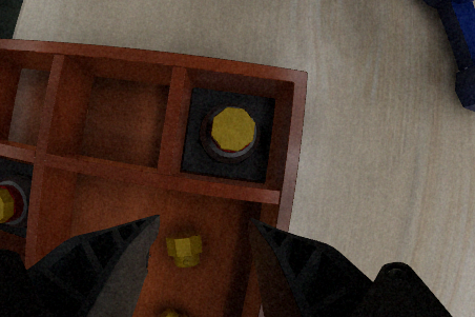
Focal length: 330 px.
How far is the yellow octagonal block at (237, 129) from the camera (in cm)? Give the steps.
Actual span ≈ 2.0 cm
Edge pixels: (212, 126), (254, 132)
Span in the image = √((254 − 212)² + (132 − 126)²) = 42 px
Distance from the camera = focal length × actual span / span in the image = 330 × 2.0 / 42 = 15.7 cm
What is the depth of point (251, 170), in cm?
18.9
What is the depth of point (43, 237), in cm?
16.4
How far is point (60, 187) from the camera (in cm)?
18.3
